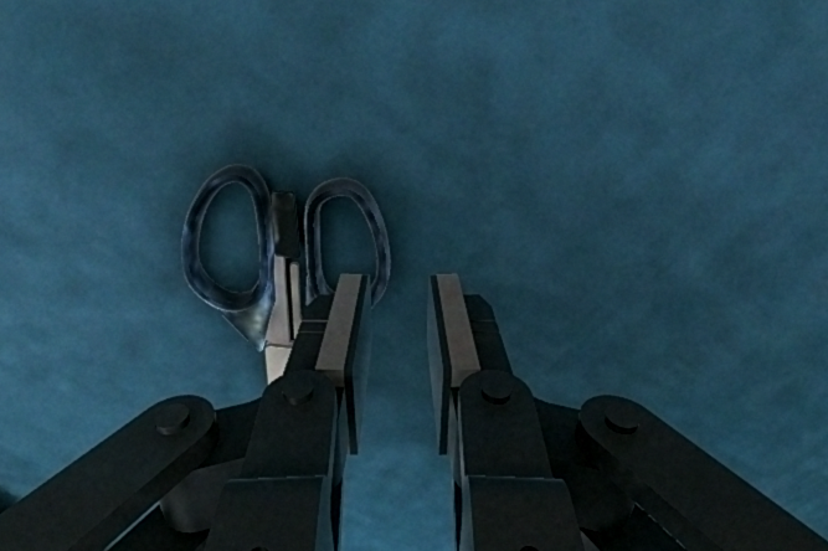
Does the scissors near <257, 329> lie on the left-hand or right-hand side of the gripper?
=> left
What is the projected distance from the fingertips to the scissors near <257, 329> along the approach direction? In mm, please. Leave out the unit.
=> 38
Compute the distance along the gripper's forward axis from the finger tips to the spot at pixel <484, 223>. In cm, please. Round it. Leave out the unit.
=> 5
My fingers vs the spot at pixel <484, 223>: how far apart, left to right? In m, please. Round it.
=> right by 0.03
